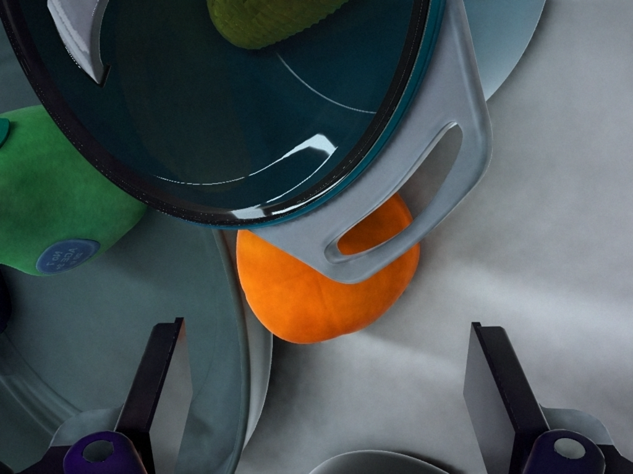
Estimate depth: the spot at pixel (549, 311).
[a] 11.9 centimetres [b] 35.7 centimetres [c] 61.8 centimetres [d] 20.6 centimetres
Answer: [d] 20.6 centimetres
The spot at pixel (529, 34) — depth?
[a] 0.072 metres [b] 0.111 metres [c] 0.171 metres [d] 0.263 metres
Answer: [c] 0.171 metres
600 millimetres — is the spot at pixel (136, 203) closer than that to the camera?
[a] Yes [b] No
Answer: [a] Yes
